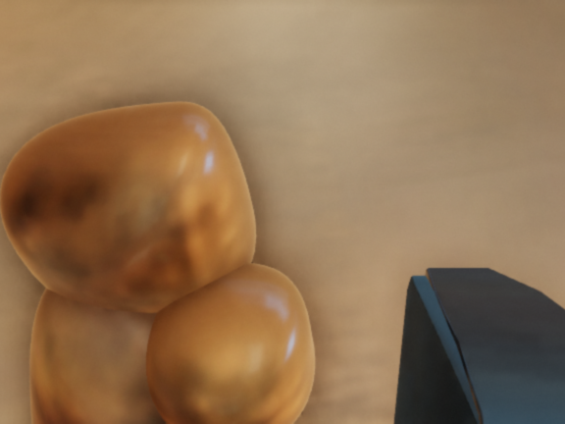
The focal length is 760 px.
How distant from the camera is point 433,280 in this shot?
7.2 centimetres

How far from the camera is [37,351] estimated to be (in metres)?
0.099

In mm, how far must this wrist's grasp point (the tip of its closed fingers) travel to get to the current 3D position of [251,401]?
16

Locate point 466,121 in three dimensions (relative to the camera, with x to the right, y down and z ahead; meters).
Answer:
(0.028, -0.014, 0.119)

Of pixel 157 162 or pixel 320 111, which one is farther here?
pixel 320 111

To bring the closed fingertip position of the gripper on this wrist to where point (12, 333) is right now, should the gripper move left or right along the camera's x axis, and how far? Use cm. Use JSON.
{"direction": "left", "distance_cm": 2.8}

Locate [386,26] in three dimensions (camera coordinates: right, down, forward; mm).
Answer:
(16, -29, 119)

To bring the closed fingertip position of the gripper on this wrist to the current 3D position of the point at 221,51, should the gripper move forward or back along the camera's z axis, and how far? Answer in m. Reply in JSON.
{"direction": "forward", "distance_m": 0.037}

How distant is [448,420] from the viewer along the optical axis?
58 mm

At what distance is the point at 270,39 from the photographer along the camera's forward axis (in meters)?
0.118

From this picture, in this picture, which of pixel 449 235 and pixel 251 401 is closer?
pixel 251 401

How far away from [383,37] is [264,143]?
2.5cm

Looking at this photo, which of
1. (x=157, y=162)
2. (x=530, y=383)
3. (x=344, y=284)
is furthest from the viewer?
(x=344, y=284)

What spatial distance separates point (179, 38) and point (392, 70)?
33 mm

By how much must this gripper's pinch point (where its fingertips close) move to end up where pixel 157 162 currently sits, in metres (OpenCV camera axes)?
(-0.001, -0.019, 0.007)

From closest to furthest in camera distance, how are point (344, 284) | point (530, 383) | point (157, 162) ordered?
point (530, 383), point (157, 162), point (344, 284)

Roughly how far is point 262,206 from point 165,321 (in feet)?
0.094

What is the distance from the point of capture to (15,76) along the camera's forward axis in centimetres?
11.6

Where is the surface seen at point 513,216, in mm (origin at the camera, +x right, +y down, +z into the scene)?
(36, 1, 119)

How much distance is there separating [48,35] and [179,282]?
48 mm

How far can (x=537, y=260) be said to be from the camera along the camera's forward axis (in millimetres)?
119

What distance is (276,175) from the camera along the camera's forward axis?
0.117 meters

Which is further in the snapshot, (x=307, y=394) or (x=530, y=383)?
(x=307, y=394)

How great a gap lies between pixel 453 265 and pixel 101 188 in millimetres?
57

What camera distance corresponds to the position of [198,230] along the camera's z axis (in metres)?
0.090

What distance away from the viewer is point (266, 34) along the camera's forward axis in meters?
0.118
